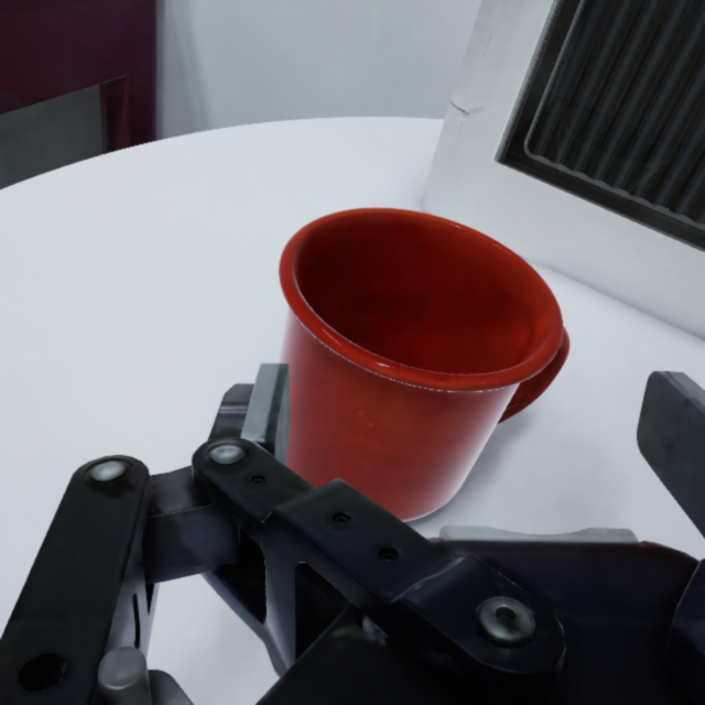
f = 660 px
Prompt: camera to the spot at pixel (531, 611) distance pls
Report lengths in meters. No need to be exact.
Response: ~0.07 m

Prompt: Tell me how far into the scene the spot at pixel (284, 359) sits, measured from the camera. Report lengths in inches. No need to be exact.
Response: ~8 in

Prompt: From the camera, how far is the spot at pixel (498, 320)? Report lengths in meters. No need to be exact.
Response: ~0.24 m

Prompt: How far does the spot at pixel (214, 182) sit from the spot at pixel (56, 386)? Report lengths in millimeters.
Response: ~179 mm

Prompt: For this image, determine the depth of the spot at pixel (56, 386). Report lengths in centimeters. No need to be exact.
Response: ~25 cm

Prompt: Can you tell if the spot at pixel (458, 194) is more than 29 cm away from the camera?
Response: yes

